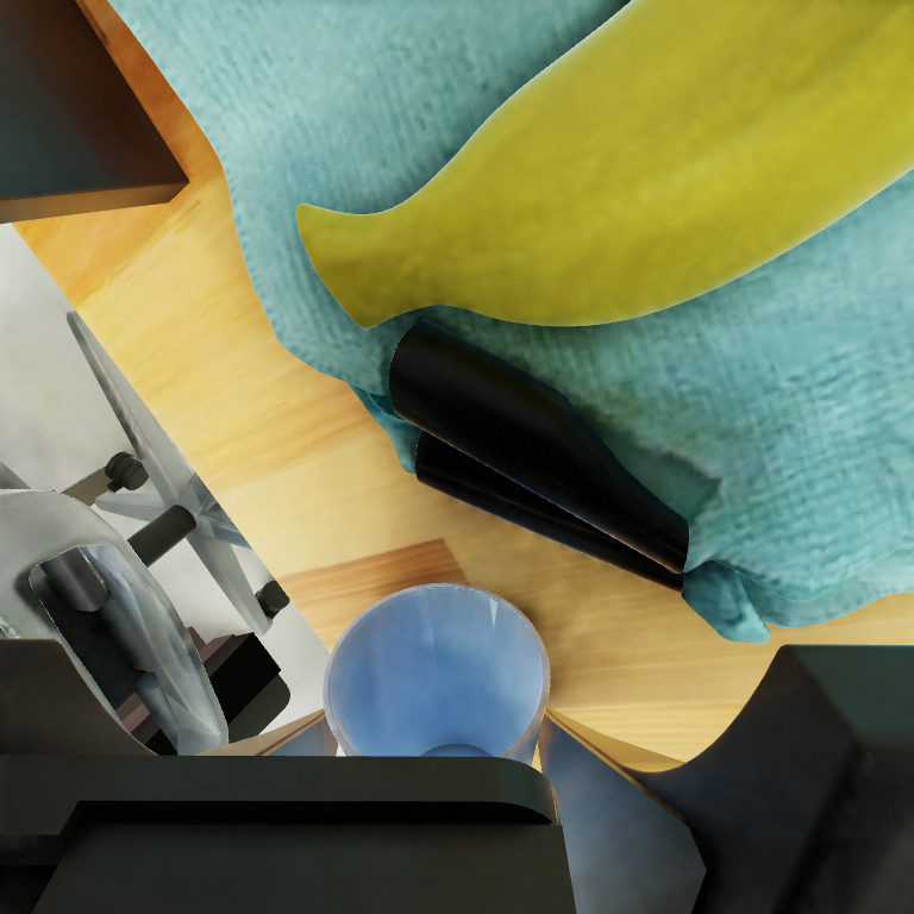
Operator: what's the forward distance to point (126,94) from the fingertips along the tool axis
Measure in centimeters.
Robot: 2.7
Operator: what's the forward distance to point (326,474) from the fingertips along the tool axis
Measure in centimeters.
Robot: 2.5
Operator: what's the forward distance to point (313,512) from the fingertips along the tool axis
Measure in centimeters.
Robot: 2.9
